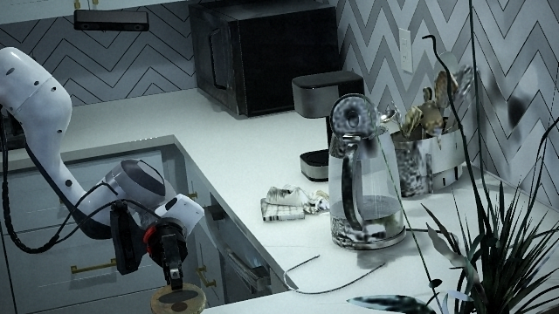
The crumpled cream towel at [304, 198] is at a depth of 2.3m.
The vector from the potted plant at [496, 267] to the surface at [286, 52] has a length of 2.0m.
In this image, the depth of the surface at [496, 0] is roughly 2.3m.
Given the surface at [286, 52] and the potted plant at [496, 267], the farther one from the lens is the surface at [286, 52].
